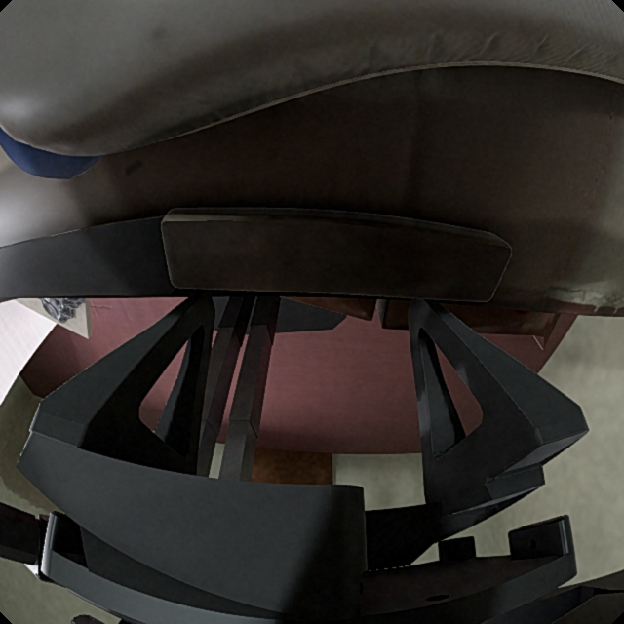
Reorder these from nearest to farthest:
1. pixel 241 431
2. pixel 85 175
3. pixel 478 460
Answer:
1. pixel 478 460
2. pixel 85 175
3. pixel 241 431

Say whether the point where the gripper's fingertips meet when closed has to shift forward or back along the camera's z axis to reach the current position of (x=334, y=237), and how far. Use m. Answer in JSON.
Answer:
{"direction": "back", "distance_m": 0.031}

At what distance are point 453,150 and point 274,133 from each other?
0.057 meters

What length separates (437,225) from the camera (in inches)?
3.49

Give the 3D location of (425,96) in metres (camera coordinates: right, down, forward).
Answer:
(0.034, -0.065, 0.069)

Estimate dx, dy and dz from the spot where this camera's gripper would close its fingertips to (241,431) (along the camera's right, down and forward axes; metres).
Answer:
(-0.139, 0.240, 0.429)

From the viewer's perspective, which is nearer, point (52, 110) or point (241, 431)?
point (52, 110)

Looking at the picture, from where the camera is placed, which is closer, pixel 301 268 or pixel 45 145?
pixel 45 145

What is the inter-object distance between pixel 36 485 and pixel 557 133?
178 millimetres

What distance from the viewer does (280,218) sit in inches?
3.25

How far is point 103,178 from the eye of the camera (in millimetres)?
84

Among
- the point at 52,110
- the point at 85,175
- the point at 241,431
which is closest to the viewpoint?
the point at 52,110

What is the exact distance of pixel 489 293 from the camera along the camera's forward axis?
0.313 feet

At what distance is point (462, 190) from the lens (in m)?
0.087

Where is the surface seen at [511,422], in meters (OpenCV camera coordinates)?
(0.043, 0.024, 0.051)

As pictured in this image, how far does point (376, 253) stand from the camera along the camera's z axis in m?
0.087

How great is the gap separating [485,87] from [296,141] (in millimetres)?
65

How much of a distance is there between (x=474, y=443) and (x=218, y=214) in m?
0.096

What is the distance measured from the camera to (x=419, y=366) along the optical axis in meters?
0.104

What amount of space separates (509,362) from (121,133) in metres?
0.097

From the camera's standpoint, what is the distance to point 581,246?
0.311 feet

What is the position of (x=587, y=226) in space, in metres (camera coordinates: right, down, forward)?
(0.123, -0.038, 0.089)

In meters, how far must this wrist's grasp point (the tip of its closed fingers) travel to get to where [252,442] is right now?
0.542

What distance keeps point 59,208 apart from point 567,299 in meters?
0.241

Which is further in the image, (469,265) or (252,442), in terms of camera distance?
(252,442)

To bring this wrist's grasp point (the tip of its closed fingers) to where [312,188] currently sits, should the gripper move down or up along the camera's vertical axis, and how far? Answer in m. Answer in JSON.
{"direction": "up", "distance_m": 0.035}

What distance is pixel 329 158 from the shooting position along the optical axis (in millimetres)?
84
